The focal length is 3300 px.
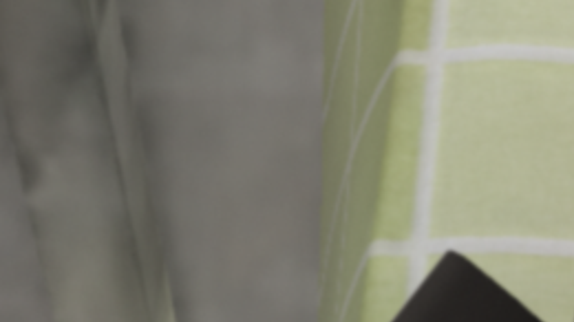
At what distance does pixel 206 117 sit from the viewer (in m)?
1.030

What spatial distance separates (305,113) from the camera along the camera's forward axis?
3.357ft

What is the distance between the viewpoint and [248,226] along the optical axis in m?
1.075

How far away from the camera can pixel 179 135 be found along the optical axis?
103.9cm

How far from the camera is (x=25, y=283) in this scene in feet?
3.658

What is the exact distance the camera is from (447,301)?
0.883 feet

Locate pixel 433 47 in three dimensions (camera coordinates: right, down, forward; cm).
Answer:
(2.5, -1.9, 55.3)

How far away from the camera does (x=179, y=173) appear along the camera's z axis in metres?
1.055

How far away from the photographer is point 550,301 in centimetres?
51.9

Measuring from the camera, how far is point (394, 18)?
56.5 cm

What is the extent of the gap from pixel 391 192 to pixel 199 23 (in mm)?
461

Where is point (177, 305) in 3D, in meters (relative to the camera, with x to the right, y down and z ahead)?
(-0.037, 0.049, 1.117)

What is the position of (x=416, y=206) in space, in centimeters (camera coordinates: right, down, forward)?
(2.1, 0.7, 53.4)
